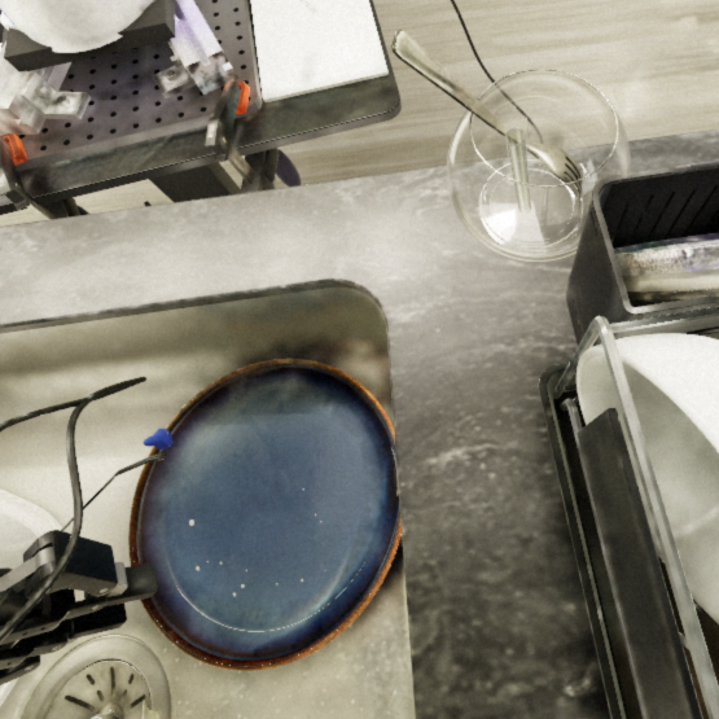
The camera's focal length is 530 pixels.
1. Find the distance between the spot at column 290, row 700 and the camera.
Depth: 47.6 centimeters.
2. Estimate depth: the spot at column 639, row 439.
Roughly 16.6 centimeters.
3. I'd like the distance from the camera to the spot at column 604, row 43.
Approximately 133.5 centimeters.
